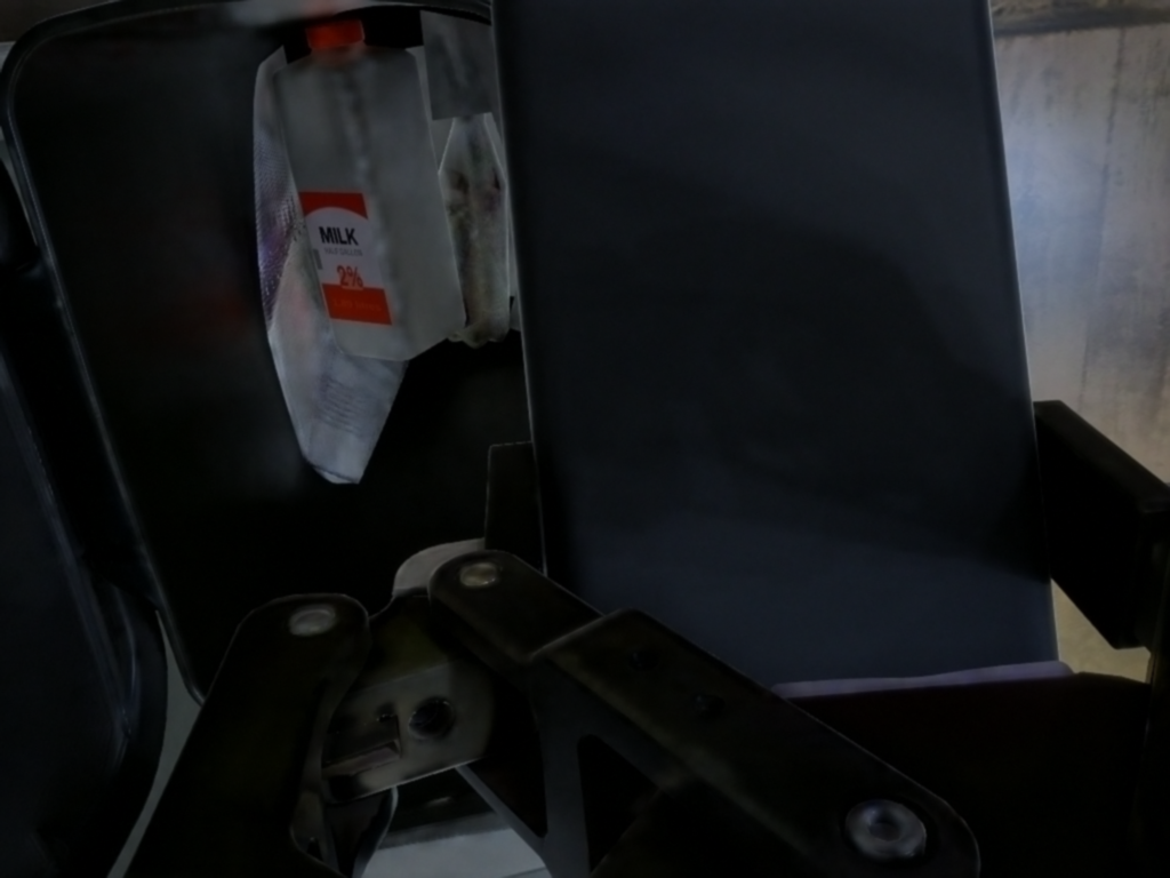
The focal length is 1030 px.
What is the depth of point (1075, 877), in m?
0.077
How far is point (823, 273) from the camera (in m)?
0.150
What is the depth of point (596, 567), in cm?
14.7
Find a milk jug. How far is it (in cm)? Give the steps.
Position in the image: (382, 169)
Opposite edges: (339, 45), (400, 361)
Size in the image = √((400 − 339)² + (361 − 45)²) = 322 px
Real size ≈ 22.9 cm
Depth = focal length × real size ÷ size in the image = 1030 × 22.9 ÷ 322 = 73.3 cm
